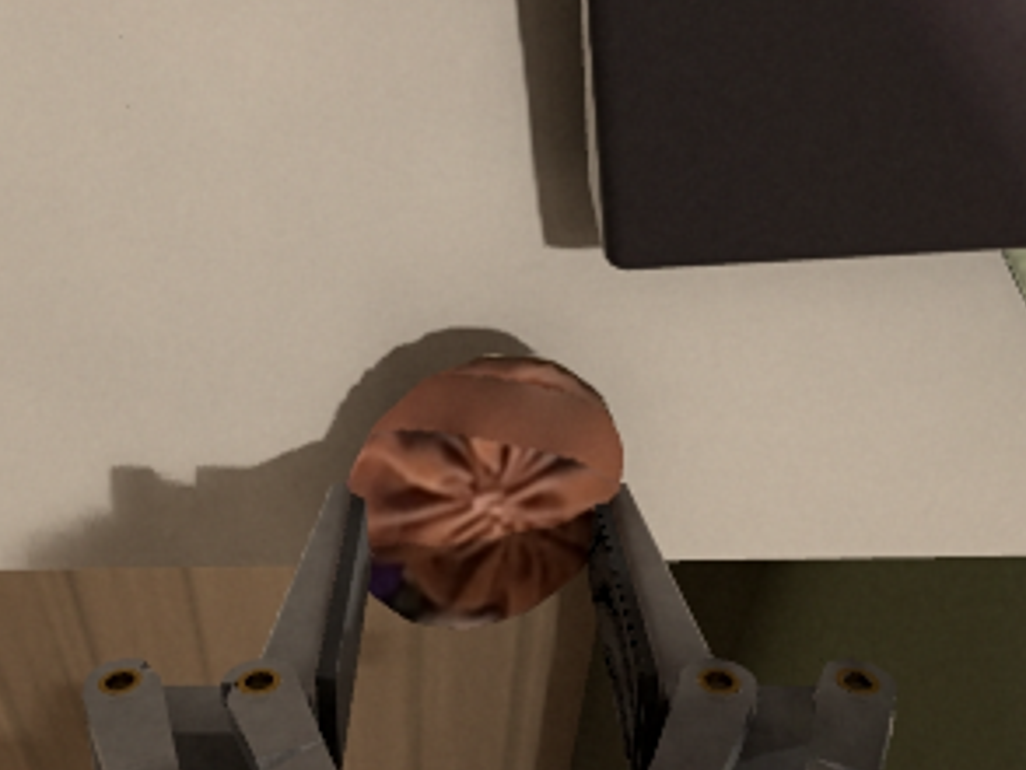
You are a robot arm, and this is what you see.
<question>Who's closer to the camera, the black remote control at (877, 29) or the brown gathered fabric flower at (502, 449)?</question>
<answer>The black remote control.</answer>
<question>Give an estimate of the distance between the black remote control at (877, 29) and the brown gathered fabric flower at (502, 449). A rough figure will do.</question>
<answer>10 cm.</answer>
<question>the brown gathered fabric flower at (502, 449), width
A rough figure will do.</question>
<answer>5 cm.</answer>
